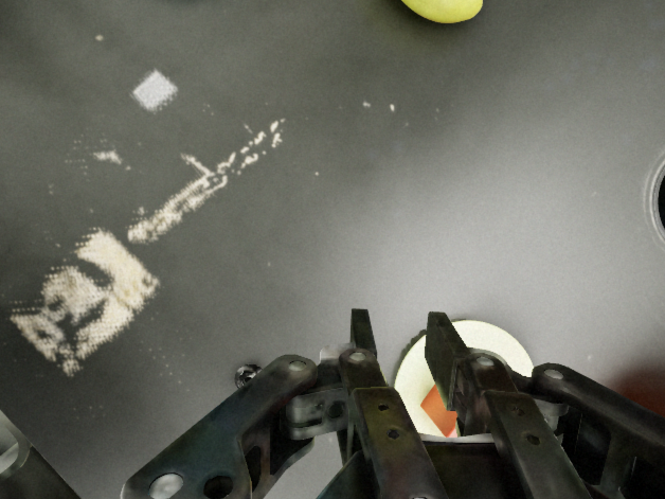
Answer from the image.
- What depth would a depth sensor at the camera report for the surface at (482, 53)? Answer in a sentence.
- The depth of the surface at (482, 53) is 25.8 cm.
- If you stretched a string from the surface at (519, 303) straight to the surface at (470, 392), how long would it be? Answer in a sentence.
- The estimated distance from the surface at (470, 392) to the surface at (519, 303) is 17.1 cm.
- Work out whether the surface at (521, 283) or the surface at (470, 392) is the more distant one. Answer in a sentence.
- Ranking the surface at (521, 283) and the surface at (470, 392) by depth, the farther comes out as the surface at (521, 283).
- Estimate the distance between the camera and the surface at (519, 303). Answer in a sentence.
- The depth of the surface at (519, 303) is 26.3 cm.
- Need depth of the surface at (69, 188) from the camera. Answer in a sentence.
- The surface at (69, 188) lies at roughly 23.1 cm from the camera.
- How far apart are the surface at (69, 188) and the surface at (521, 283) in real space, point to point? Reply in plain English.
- Straight-line distance, the surface at (69, 188) to the surface at (521, 283): 28.6 cm.
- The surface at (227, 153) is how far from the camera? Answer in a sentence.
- Looking through the camera, the surface at (227, 153) is about 24.1 cm away.
